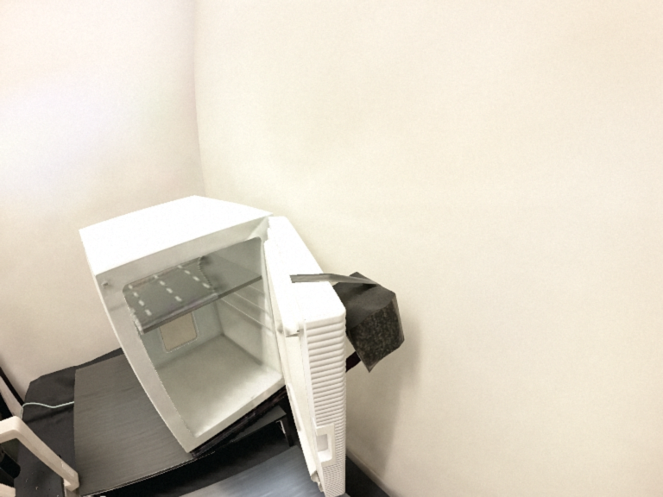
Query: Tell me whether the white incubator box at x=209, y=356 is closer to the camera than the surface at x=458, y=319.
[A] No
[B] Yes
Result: [A]
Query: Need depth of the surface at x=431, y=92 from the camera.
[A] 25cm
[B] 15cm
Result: [A]
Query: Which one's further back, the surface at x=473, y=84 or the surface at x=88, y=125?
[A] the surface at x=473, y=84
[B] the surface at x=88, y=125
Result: [B]
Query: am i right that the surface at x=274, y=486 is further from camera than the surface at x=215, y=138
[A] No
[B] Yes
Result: [A]
